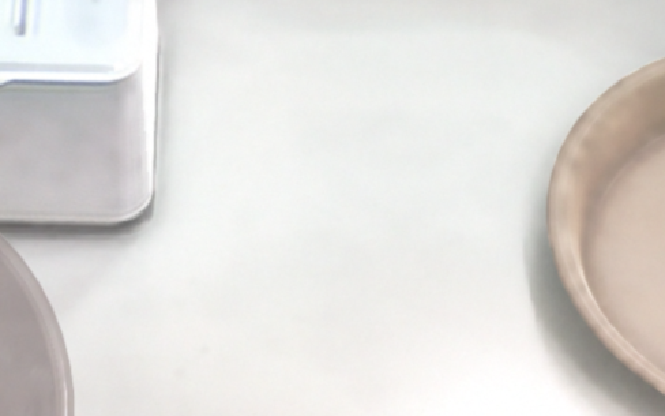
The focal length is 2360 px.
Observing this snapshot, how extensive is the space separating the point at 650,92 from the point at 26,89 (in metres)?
0.255

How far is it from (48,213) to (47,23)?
0.085m

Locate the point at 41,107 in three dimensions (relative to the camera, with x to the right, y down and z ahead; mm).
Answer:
(-106, -37, 860)

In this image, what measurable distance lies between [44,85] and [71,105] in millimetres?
14

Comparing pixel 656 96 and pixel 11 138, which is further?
pixel 656 96

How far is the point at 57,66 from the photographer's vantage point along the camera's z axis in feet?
2.780

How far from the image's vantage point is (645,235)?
928 millimetres

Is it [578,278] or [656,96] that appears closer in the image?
[578,278]

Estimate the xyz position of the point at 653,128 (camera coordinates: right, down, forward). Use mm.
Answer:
(129, -32, 955)

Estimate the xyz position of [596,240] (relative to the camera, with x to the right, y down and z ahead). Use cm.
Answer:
(10.3, 1.3, 92.5)

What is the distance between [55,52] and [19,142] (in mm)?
43

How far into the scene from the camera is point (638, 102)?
37.12 inches

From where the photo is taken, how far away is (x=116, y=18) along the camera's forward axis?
862 mm

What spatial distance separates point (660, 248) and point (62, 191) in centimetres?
23.4

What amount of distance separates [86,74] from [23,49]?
2.5cm

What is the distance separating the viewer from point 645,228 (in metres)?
0.930

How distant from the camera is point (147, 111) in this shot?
0.893m

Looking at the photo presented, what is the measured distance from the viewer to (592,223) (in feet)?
3.047

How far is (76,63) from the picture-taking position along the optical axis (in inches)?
33.38

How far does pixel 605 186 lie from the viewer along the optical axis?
94.0cm
